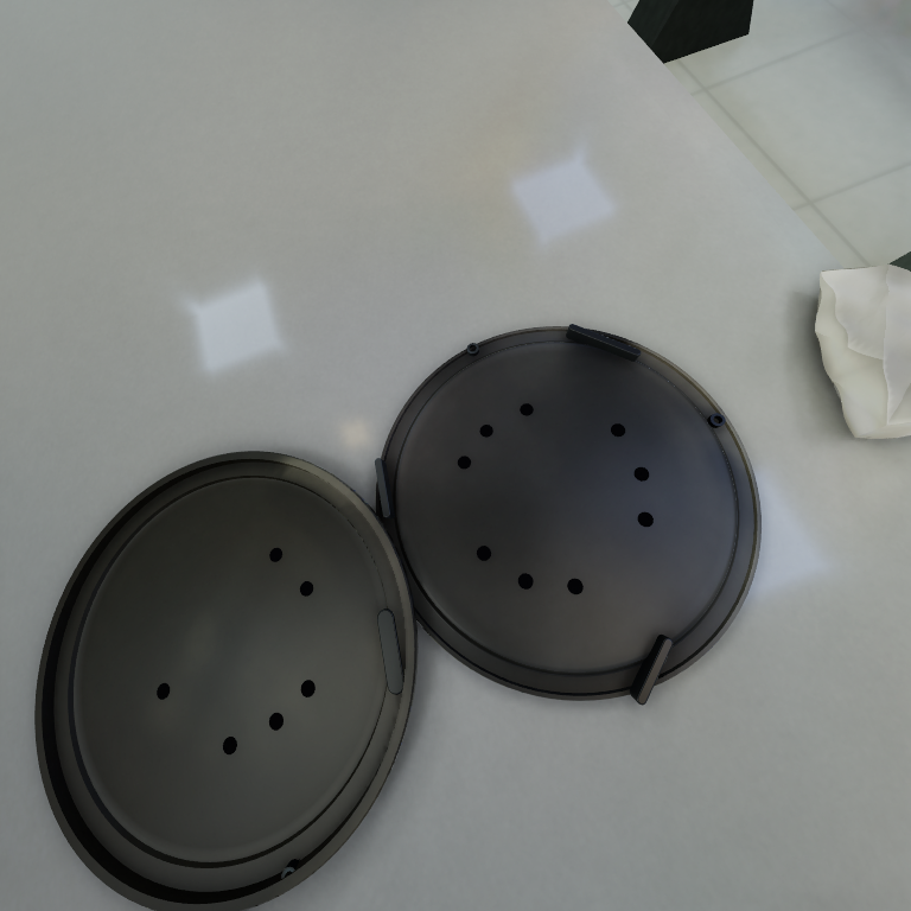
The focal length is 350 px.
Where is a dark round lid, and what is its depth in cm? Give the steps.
Location: (489, 478)
Endpoints: (429, 375), (706, 652)
Span in the image = √((706 − 429)² + (652 − 375)²) = 392 px
Actual span ≈ 20.4 cm
Distance = focal length × actual span / span in the image = 350 × 20.4 / 392 = 18.2 cm
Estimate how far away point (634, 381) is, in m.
0.20
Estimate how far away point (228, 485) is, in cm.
21.0
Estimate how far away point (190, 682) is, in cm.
18.4
